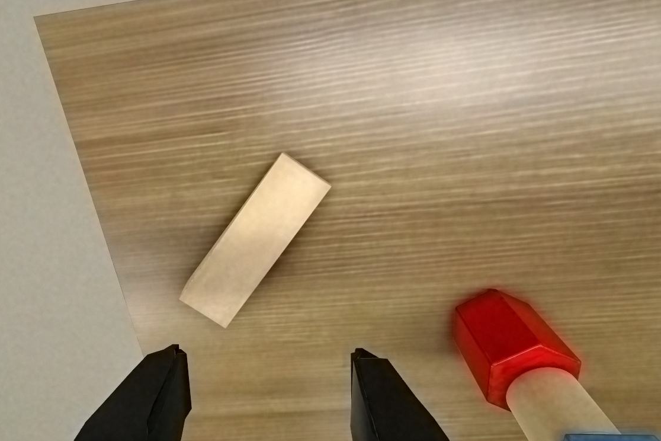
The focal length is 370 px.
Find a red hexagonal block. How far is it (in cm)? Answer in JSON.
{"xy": [499, 325], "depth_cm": 17.4}
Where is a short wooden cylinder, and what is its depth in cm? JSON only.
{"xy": [543, 419], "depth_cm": 14.3}
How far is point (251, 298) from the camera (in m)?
0.206
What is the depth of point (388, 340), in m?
0.209
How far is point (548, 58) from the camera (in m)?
0.156
